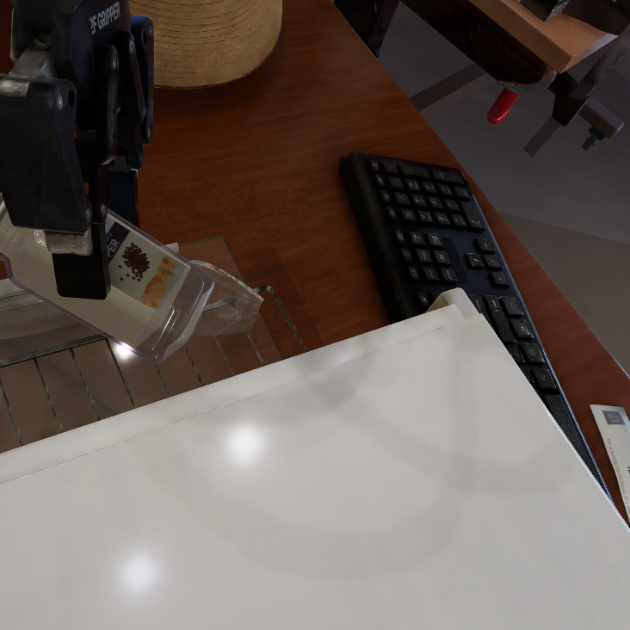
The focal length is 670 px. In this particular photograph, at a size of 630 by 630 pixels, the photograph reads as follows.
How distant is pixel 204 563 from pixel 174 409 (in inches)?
2.14

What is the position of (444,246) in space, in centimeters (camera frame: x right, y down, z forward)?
(11.6, -6.1, 60.0)

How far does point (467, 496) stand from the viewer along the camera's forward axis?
0.254 metres

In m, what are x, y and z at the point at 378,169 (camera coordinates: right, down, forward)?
(0.058, -0.133, 0.615)

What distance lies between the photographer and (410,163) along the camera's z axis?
2.136 feet

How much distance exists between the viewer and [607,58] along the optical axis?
81.9 cm

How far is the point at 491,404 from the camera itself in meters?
0.282

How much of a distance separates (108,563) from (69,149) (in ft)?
0.446

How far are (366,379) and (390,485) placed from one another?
0.144 feet

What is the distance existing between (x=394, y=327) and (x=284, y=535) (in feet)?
0.342

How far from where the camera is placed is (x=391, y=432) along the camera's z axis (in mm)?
259

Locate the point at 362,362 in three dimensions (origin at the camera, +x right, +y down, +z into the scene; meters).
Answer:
(0.020, 0.020, 0.273)

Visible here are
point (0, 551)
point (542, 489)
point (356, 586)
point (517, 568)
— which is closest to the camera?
point (0, 551)

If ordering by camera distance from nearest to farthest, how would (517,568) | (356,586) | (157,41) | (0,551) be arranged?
(0,551) → (356,586) → (517,568) → (157,41)

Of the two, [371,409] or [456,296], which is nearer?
[371,409]

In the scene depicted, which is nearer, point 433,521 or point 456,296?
point 433,521

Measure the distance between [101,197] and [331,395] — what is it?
0.121m

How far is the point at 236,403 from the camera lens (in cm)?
24.6

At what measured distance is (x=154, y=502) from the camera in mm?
218

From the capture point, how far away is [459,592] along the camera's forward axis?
9.16 inches

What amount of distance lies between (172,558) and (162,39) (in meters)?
0.473

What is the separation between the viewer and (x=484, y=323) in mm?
307

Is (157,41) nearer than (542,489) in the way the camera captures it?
No
